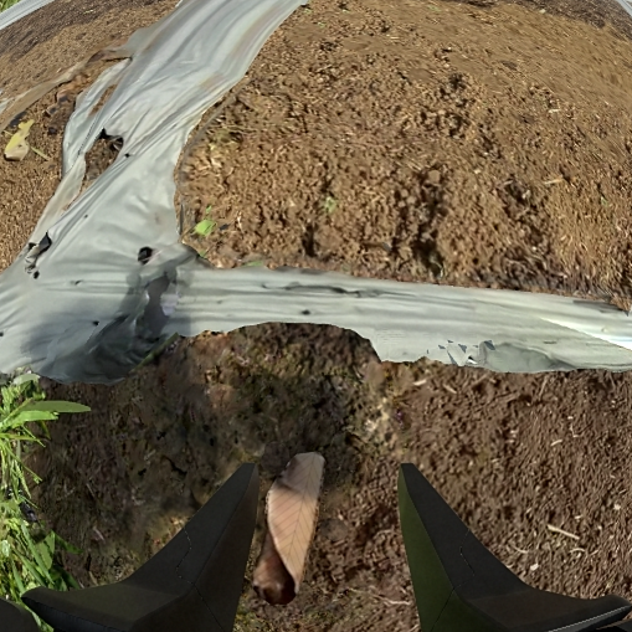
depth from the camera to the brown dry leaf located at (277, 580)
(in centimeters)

I'd say 17.4 centimeters.

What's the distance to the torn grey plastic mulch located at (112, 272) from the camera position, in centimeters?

About 19.5 centimeters.

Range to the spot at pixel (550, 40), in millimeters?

Looks like 289 millimeters.

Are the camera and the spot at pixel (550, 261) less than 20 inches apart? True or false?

True

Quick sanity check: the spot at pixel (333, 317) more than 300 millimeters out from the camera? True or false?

False

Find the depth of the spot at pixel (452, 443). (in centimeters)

Somewhere near 20.0 centimeters.

